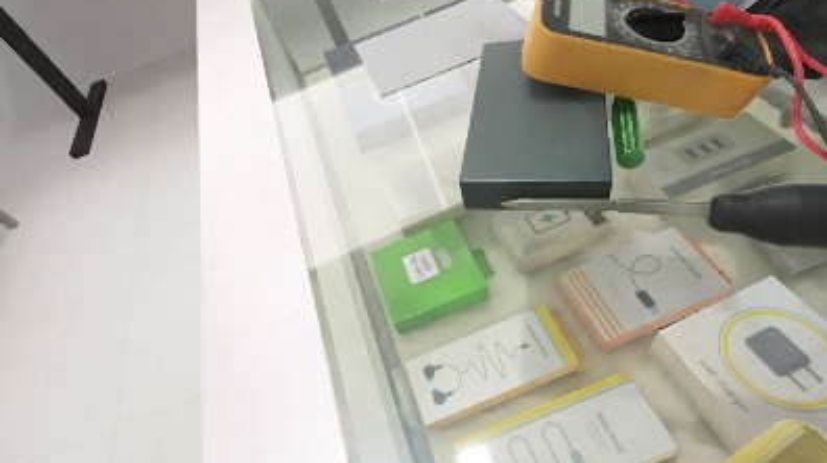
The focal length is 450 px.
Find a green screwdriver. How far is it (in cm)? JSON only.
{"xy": [621, 119], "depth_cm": 28.8}
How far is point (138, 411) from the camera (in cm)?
117.3
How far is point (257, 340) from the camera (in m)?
0.27
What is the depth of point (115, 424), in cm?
116.6
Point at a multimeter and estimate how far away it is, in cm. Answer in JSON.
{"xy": [631, 46], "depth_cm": 26.3}
